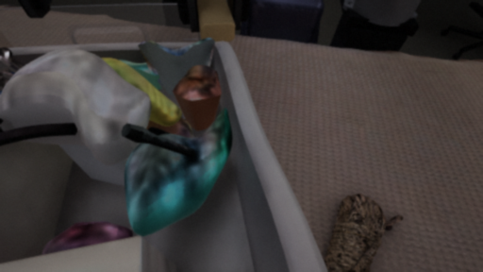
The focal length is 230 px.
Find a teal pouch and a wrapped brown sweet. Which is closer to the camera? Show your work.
Teal pouch: pixel (164, 172), depth ≈ 6.9 cm
Wrapped brown sweet: pixel (199, 90), depth ≈ 11.3 cm
Comparison: 6.9 < 11.3
Closer to the camera: teal pouch
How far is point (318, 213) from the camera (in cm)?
30.2
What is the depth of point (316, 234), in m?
0.29
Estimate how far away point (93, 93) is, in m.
0.07
